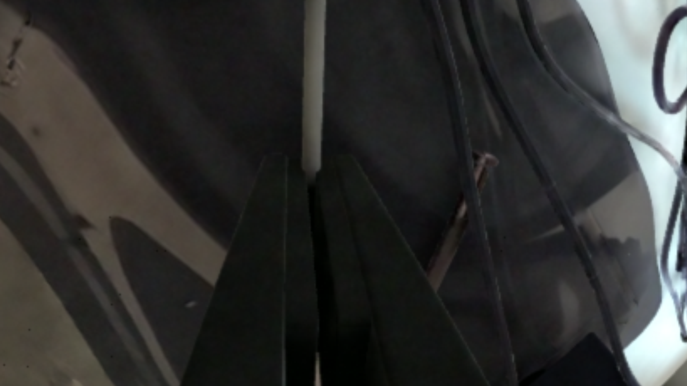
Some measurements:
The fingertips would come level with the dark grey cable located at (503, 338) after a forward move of 1.7 cm.
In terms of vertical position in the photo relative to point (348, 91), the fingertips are further down.
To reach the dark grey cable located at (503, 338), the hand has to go right.
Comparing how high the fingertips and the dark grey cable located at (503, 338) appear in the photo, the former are higher.
